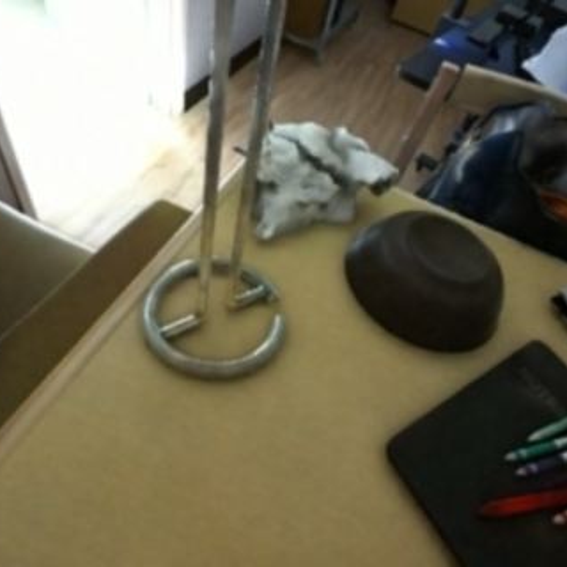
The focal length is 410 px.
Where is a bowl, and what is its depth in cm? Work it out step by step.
Position in the image: (450, 307)
Endpoints: (350, 241), (499, 315)
Size in pixels = sqrt((499 - 350)**2 + (315 - 241)**2) = 166 px
Real size ~ 18.3 cm
Distance from the camera = focal length * real size / size in pixels = 410 * 18.3 / 166 = 45.2 cm
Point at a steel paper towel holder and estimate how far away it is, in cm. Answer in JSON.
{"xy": [218, 112], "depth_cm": 22.5}
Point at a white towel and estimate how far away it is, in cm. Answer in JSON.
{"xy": [314, 172], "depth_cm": 50.0}
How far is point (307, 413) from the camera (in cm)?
36.4
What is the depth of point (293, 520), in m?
0.31
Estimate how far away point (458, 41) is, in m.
1.05
